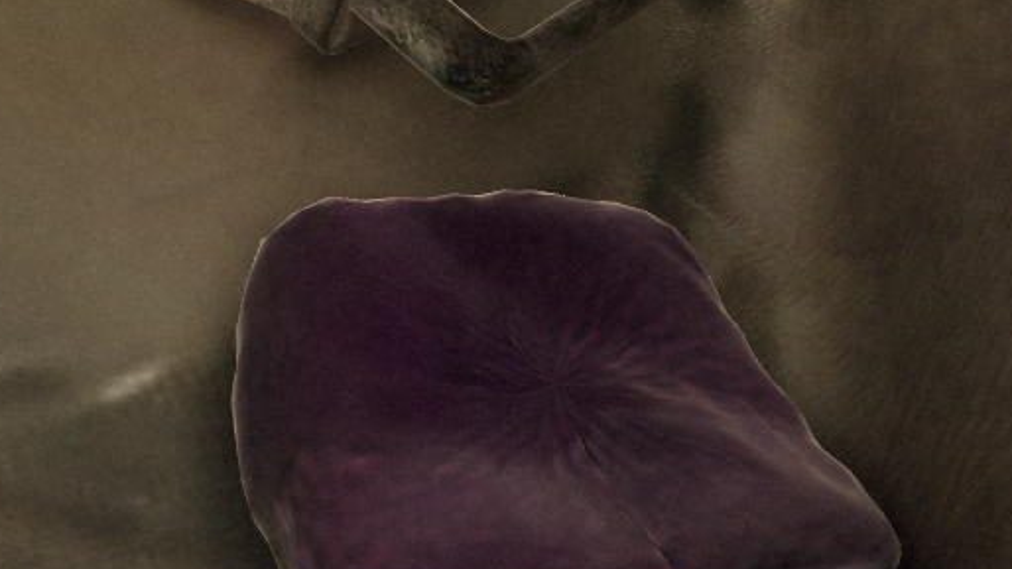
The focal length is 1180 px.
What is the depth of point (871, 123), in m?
0.19
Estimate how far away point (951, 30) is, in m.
0.17
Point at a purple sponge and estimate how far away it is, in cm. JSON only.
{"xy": [414, 353], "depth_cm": 13.8}
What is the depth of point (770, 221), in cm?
19.9
